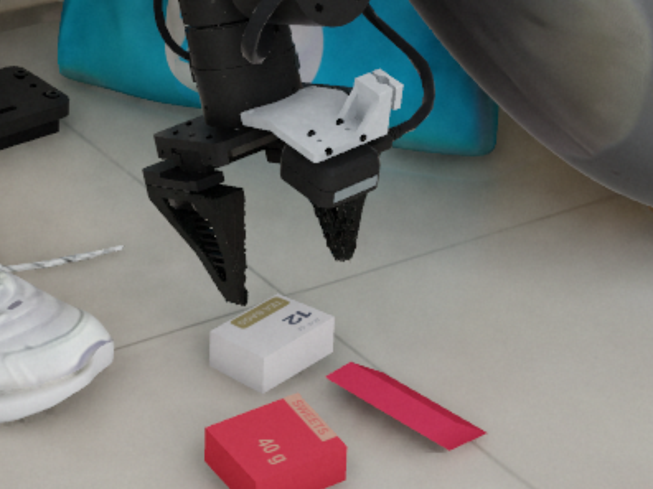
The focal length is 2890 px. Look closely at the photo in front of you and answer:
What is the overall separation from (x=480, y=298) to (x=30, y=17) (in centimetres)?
48.7

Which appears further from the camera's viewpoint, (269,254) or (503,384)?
(269,254)

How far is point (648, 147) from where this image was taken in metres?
1.680

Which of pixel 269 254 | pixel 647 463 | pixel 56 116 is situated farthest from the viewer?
pixel 56 116

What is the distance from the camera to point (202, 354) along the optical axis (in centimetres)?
169.5

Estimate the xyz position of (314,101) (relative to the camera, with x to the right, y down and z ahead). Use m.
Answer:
(-0.007, -0.077, 1.562)

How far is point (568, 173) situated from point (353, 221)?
31.2cm

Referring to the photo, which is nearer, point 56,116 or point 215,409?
point 215,409

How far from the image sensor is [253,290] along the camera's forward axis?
69.40 inches

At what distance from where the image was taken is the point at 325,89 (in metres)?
1.582

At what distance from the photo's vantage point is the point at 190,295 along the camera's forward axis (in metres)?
1.755

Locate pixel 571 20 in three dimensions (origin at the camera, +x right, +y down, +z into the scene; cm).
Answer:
(13.8, -12.7, 163.9)

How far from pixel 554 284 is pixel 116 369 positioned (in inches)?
11.32

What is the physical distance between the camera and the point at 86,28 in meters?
1.977

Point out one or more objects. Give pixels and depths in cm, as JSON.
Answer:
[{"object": "white printed carton", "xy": [243, 348], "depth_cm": 165.6}, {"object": "red box", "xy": [274, 451], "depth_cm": 156.1}]

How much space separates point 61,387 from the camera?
1.608 m

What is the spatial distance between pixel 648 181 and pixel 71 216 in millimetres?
375

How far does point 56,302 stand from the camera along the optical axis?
165.2cm
